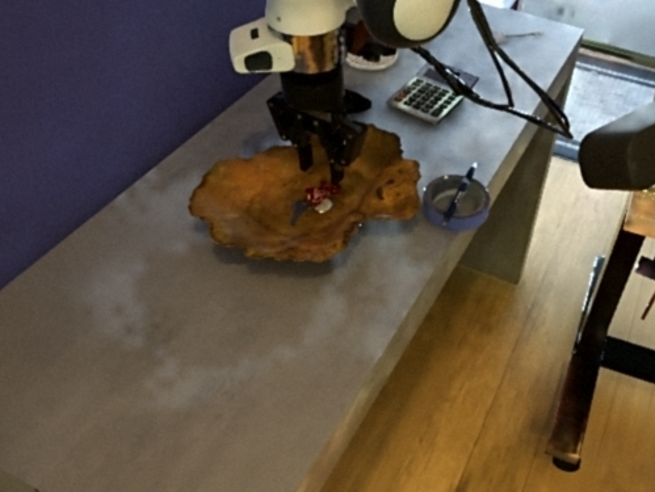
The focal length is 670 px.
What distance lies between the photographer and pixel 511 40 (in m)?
1.282

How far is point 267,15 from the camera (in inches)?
29.42

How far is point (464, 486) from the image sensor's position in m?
1.423

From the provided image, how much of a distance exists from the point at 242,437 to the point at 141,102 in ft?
1.669

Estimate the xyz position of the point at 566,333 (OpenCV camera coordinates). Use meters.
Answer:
(0.639, 0.235, 1.691)

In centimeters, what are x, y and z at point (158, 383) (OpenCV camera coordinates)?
(-17.7, 15.1, 76.6)

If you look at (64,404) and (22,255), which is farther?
(22,255)

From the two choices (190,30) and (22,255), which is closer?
(22,255)

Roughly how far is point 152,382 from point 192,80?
1.636 ft

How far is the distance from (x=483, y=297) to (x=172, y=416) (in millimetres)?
1215

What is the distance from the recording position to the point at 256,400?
2.435 ft

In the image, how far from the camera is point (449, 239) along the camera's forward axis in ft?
2.956

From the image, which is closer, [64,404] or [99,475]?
[99,475]

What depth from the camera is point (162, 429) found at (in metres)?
0.726

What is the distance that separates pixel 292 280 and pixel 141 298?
0.178 meters

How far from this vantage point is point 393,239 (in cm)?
90.6

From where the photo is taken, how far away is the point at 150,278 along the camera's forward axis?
87.6 centimetres
